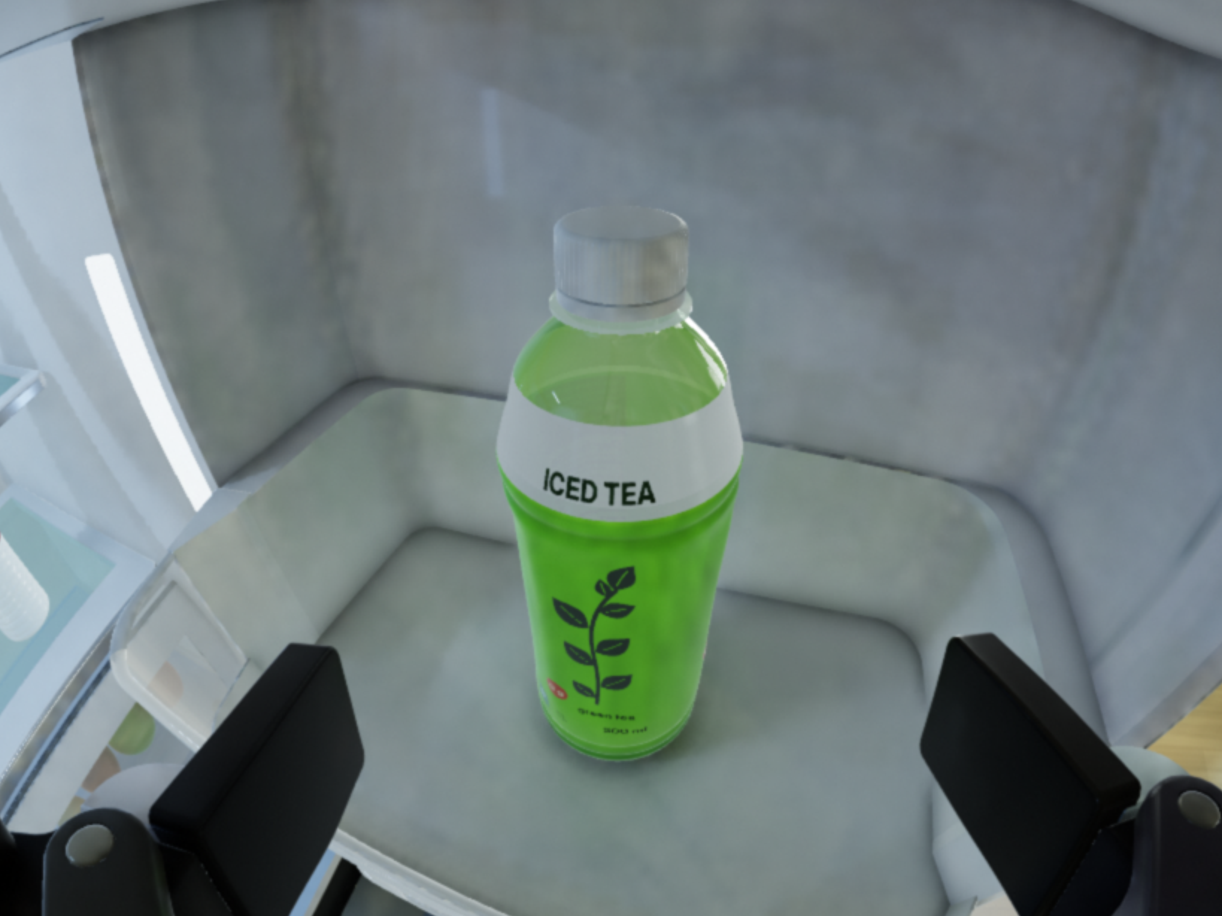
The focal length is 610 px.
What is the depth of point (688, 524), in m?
0.143
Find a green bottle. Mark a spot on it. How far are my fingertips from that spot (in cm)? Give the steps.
Where the fingertips would meet: pixel (646, 660), depth ≈ 9.1 cm
Green bottle: pixel (661, 425), depth ≈ 12.8 cm
Ahead = object depth − fingertip depth = 12.8 − 9.1 = 3.7 cm
Right of the fingertips ≈ 0.5 cm
Down from the fingertips ≈ -4.0 cm
Distance = √(ahead² + right² + down²) = √(3.7² + 0.5² + (-4.0)²) = 5.5 cm
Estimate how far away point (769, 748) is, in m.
0.244
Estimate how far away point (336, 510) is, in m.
0.275
